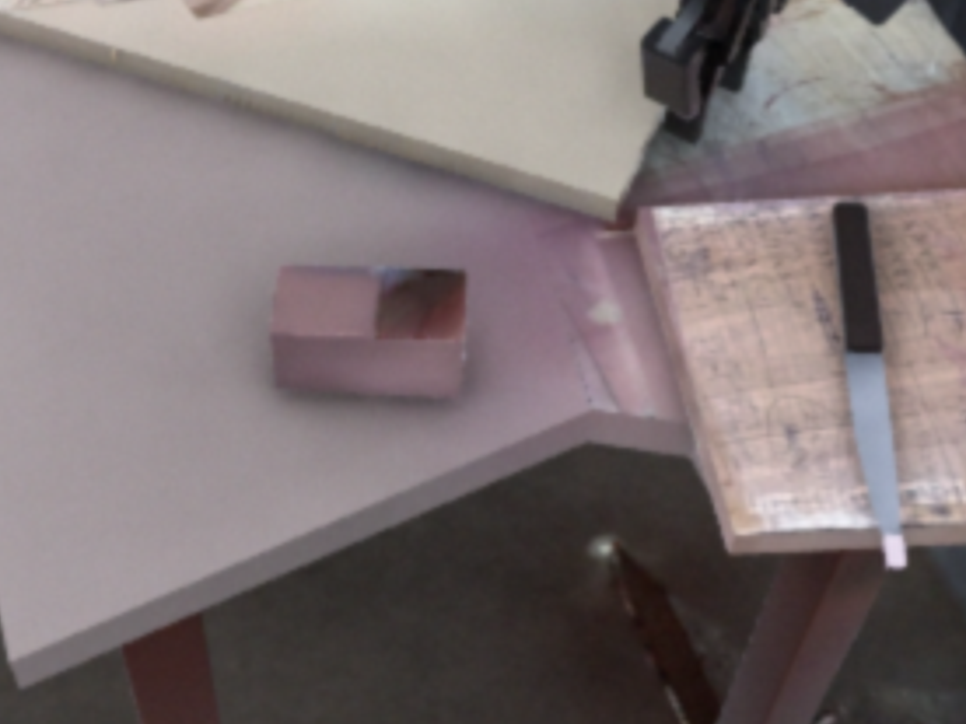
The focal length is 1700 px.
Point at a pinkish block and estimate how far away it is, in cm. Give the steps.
Position in the image: (337, 351)
Endpoints: (270, 324), (464, 334)
Size in pixels = √((464 - 270)² + (334 - 324)²) = 194 px
Physical size ≈ 9.5 cm
Depth = focal length × physical size / size in pixels = 1700 × 9.5 / 194 = 83.2 cm
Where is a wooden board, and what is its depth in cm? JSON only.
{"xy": [775, 449], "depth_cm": 81.0}
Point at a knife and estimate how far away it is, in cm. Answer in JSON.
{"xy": [887, 501], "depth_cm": 78.3}
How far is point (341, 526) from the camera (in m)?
0.830
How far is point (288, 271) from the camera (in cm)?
85.0
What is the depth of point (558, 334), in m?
0.880
